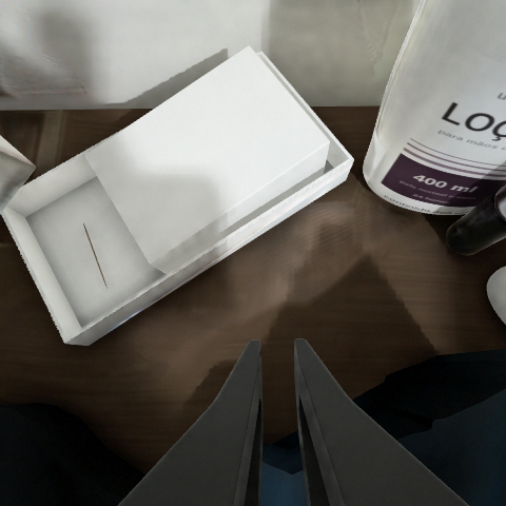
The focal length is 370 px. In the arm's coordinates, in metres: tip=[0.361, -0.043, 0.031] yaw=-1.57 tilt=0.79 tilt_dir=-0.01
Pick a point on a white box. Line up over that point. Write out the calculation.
White box: pixel (153, 217)
Where the gripper would land: (275, 358)
Error right in the picture ≈ -0.057 m
Error up in the picture ≈ 0.067 m
Picture right, in the arm's axes = (cos(yaw), sin(yaw)) = (cos(-1.57), sin(-1.57)) = (0.001, -1.000)
Picture up, in the arm's axes = (-sin(yaw), cos(yaw)) = (1.000, 0.001)
Move = error right · picture right + error up · picture up = -0.057 · (0.001, -1.000) + 0.067 · (1.000, 0.001) = (0.067, 0.057) m
New position = tip + move = (0.361, -0.043) + (0.067, 0.057) = (0.428, 0.014) m
Length of the move = √(0.067² + 0.057²) = 0.088 m
Lined up to begin with (within 0.02 m)? 0.088 ≥ 0.02, so no
